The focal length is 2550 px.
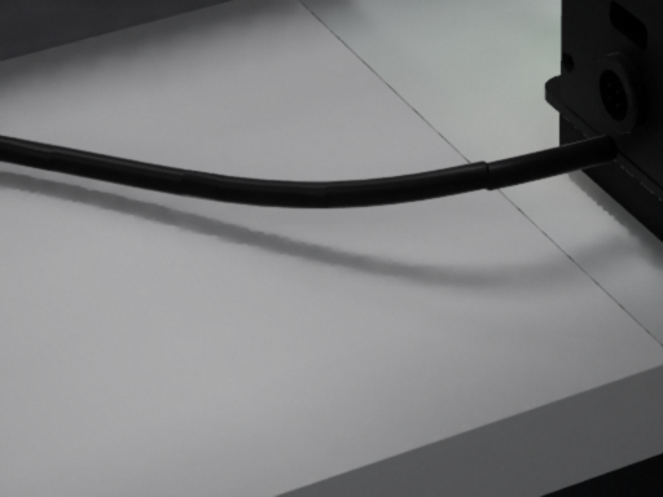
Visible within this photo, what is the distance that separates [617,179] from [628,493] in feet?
2.228

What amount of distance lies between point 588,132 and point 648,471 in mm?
658

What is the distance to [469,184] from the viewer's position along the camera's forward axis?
0.565 m

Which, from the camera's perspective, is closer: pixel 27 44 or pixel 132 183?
pixel 132 183

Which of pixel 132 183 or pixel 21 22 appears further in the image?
pixel 21 22

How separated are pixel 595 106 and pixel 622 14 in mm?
25

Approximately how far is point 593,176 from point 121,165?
112mm

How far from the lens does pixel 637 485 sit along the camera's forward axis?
1.244 meters

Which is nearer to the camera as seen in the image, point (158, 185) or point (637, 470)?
point (158, 185)

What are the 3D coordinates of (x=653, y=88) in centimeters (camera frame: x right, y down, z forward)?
(7.0, -3.5, 55.7)

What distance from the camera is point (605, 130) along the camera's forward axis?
0.583 meters

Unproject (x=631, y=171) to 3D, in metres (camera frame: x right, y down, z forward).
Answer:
(0.068, -0.017, 0.577)

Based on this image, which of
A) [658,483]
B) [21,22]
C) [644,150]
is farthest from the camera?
[658,483]

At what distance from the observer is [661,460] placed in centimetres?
121.3

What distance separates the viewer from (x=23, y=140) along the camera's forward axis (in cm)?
61.3

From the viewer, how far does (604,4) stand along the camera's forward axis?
56.7 centimetres

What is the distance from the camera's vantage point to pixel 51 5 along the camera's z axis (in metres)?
0.662

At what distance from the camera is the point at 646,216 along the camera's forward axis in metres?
0.587

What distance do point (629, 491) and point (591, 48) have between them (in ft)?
2.298

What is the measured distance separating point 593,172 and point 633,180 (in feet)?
0.063

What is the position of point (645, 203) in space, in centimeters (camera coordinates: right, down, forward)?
(7.2, -1.0, 58.6)

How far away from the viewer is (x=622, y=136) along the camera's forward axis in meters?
0.577

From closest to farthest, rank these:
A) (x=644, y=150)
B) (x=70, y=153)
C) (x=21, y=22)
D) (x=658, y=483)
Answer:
(x=644, y=150)
(x=70, y=153)
(x=21, y=22)
(x=658, y=483)
